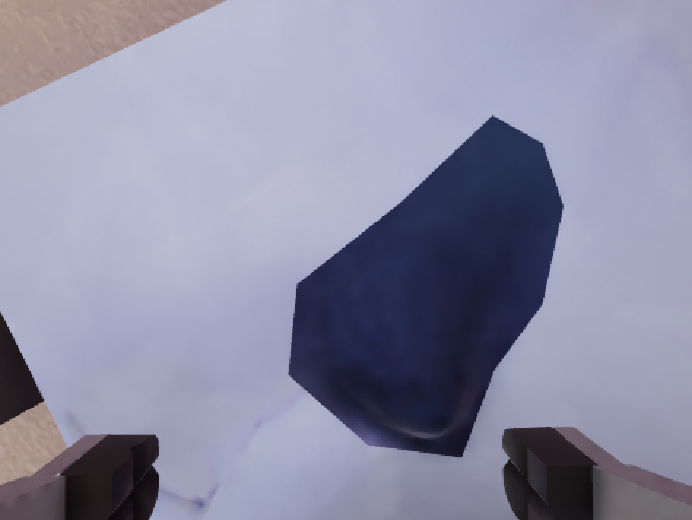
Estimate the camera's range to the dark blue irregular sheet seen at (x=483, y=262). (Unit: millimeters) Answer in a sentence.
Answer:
Looking through the camera, the dark blue irregular sheet seen at (x=483, y=262) is about 223 millimeters away.
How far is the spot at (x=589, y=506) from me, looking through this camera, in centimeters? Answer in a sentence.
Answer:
From the lens, the spot at (x=589, y=506) is about 7.0 centimeters away.
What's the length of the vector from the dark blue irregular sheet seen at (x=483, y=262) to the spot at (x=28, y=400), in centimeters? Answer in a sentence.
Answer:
The Euclidean distance from the dark blue irregular sheet seen at (x=483, y=262) to the spot at (x=28, y=400) measures 57.6 centimeters.
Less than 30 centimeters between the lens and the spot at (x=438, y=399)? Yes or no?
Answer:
Yes.
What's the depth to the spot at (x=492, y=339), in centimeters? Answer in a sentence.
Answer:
The distance from the camera to the spot at (x=492, y=339) is 22.6 centimeters.
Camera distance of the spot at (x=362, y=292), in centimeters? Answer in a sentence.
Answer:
Relative to the camera, the spot at (x=362, y=292) sits at a depth of 22.0 centimeters.
